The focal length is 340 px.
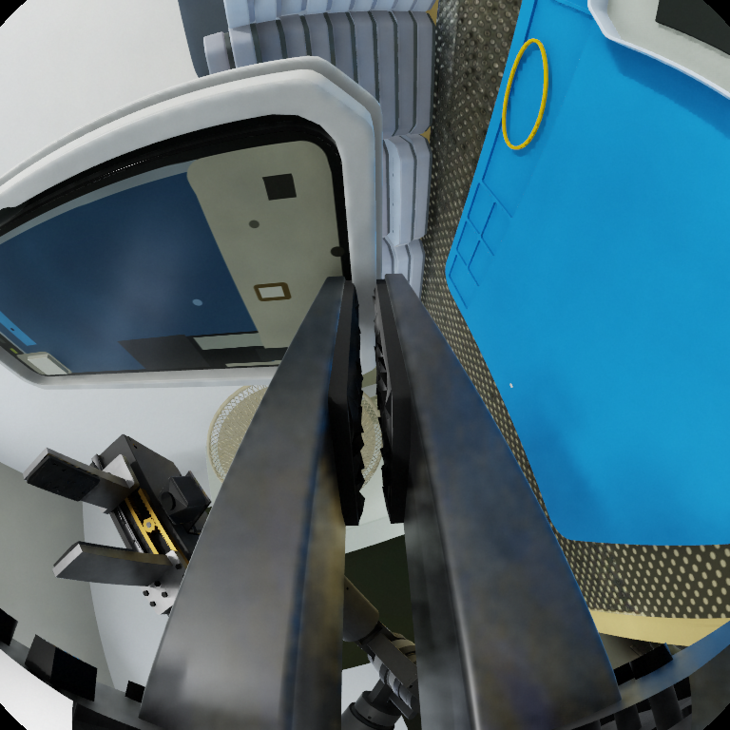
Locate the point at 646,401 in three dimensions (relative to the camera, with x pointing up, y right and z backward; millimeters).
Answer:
(-14, 107, -99)

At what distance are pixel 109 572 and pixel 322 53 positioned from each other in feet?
0.93

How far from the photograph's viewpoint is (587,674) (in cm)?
1.0

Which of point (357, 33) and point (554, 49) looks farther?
point (357, 33)

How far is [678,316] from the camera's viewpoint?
78mm

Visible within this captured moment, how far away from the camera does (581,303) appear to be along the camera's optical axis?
0.406ft

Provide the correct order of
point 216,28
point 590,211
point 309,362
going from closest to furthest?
1. point 309,362
2. point 590,211
3. point 216,28

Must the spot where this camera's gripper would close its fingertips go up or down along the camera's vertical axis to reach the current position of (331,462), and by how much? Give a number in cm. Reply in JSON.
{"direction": "down", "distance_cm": 1.8}

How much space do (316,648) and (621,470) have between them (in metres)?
0.16

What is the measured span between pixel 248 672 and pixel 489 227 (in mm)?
203

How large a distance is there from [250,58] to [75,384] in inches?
6.41

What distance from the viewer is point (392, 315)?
0.175ft

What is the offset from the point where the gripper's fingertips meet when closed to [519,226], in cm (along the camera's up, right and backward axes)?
(5.9, 7.5, -6.9)

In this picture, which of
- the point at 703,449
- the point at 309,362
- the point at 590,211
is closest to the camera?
the point at 309,362

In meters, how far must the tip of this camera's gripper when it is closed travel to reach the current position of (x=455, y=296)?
0.18

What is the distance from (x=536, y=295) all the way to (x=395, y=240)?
142mm

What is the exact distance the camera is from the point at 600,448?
0.13 meters

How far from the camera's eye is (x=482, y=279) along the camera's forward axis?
0.20 metres

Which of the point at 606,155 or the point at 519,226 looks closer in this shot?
the point at 606,155

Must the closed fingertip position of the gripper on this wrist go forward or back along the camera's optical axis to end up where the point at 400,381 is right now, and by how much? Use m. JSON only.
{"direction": "back", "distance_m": 0.041}

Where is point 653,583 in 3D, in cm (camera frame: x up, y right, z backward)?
(-10.6, 14.0, -9.9)

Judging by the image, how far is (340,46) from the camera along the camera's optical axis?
125 mm

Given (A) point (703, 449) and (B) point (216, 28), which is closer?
(A) point (703, 449)

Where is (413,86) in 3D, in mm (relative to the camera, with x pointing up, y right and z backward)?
(169, 29, -159)

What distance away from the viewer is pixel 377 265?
0.247ft

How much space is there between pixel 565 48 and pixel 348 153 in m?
0.12

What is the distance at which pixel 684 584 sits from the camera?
0.08 metres
